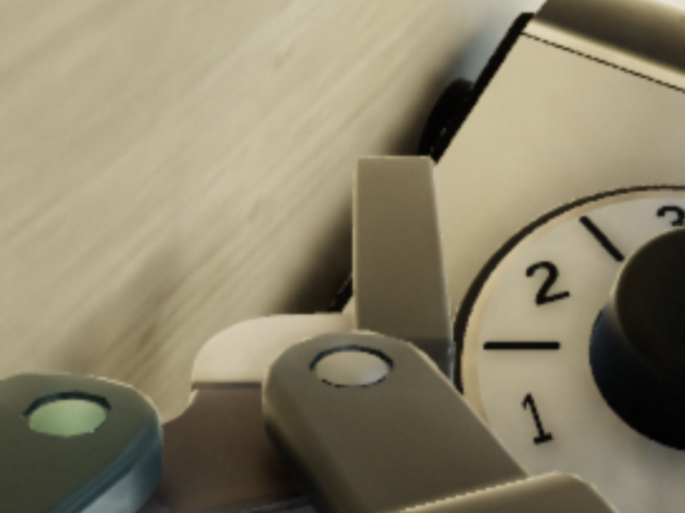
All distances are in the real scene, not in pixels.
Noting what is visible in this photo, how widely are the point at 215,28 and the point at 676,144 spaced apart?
0.235 ft

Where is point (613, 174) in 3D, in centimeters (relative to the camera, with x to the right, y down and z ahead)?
(3.2, -1.0, 21.1)

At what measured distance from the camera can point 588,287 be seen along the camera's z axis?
191 mm

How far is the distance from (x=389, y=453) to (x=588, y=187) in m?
0.103

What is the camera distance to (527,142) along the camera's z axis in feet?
0.702

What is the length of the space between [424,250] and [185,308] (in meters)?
0.049

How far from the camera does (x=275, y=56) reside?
0.181 meters

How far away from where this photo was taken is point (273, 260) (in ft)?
0.675

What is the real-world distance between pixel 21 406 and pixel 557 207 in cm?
9.6

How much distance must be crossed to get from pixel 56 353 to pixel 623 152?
81 millimetres

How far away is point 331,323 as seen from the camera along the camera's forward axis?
0.137 meters

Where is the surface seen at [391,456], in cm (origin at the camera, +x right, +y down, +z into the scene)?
(0.3, 1.2, 11.1)

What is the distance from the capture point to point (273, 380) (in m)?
0.120

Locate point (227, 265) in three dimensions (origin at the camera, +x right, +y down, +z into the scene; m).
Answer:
(-0.012, 0.001, 0.193)

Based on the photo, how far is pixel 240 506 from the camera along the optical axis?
0.117m

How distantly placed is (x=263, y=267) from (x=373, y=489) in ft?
0.317

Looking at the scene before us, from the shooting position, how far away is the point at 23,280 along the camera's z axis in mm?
149

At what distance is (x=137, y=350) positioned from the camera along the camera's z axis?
17.9 cm
